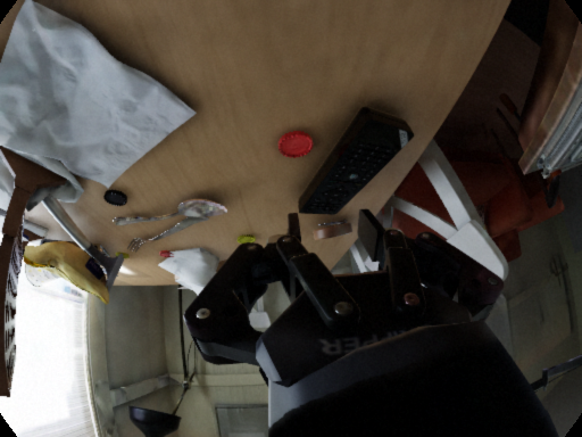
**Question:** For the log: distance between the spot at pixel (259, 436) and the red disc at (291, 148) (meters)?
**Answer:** 1.588m.

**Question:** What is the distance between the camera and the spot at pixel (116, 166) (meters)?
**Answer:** 0.198m.

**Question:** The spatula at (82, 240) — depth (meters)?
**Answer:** 0.275m.

